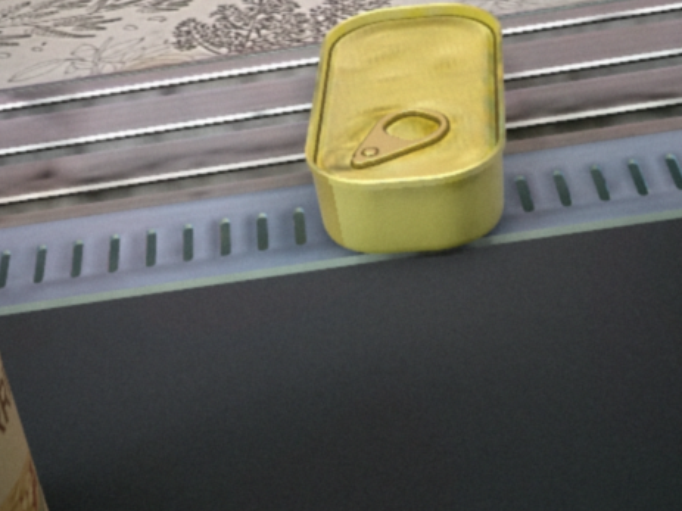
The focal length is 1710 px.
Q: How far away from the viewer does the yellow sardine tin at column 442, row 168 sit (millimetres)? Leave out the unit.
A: 468
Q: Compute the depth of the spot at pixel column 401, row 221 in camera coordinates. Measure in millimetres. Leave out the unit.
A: 469
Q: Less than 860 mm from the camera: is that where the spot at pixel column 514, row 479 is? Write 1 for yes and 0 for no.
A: 1
